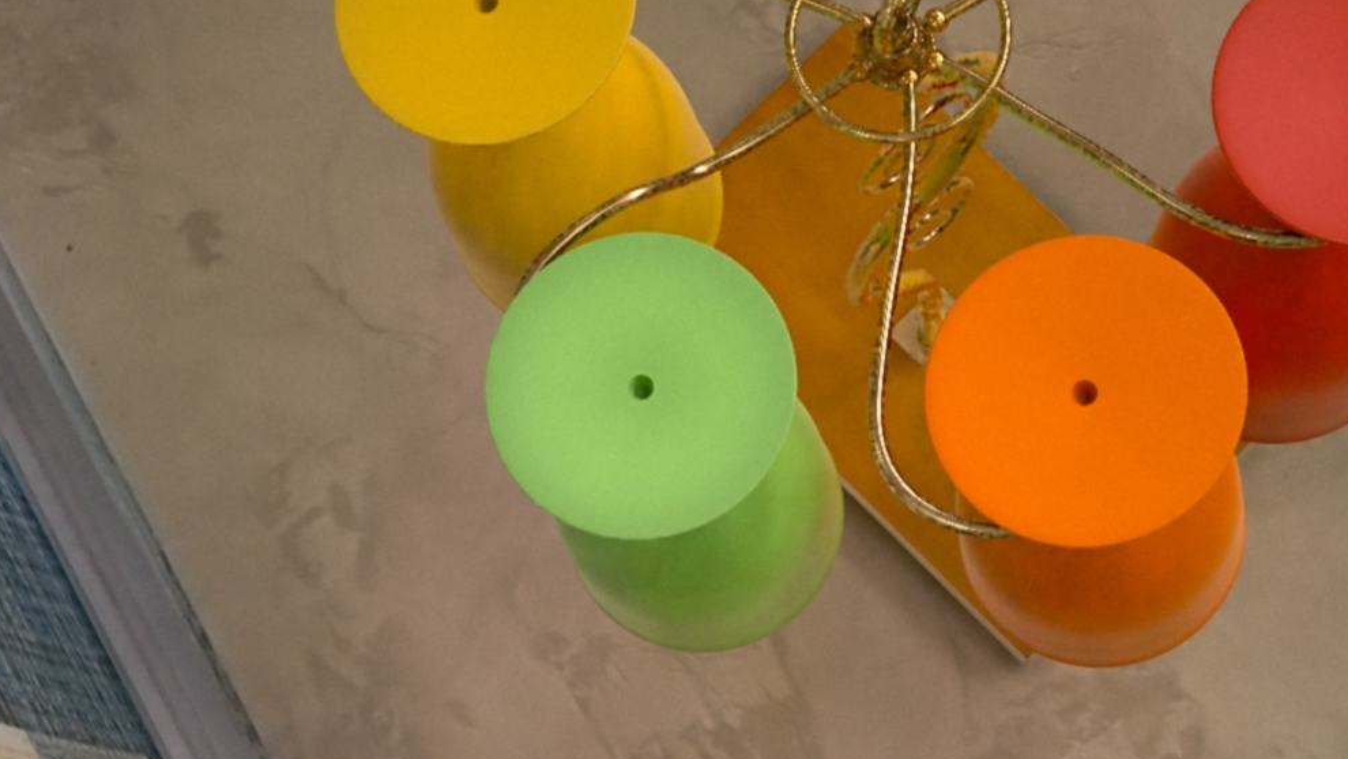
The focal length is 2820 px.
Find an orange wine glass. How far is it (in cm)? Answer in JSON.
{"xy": [1066, 408], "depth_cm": 66.6}
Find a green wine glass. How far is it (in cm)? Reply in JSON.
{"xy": [708, 478], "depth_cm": 67.2}
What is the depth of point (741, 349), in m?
0.675
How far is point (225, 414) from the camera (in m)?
1.045
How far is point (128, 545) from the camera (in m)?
1.077
